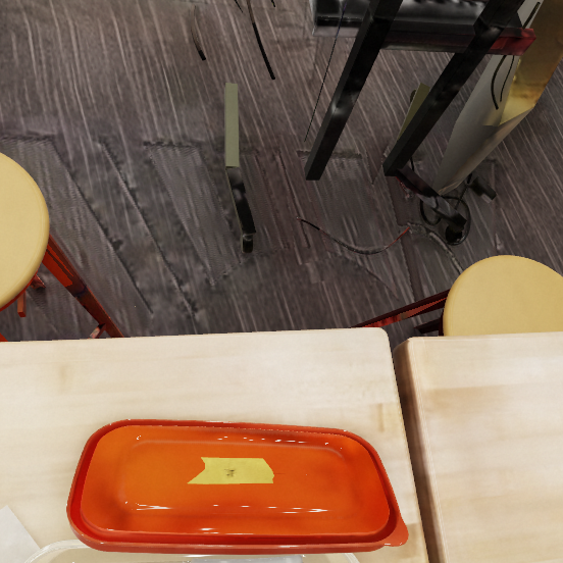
Is point 483,333 or is point 326,335 the farther one from the camera? Answer: Probably point 483,333.
What is the depth value of point 458,226? Answer: Roughly 161.4 cm.
From where this photo was taken, how far away is point 56,536? Answer: Maybe 38.3 cm.
So how far away from us is point 246,457 in this picture? Answer: Approximately 39.4 cm.
Of the two, point 346,347 and point 543,81, which is closest to the camera? Answer: Point 346,347 is nearer the lens.
Measure how far point 246,457 and point 483,333 are from each other. Answer: Approximately 61.7 cm.
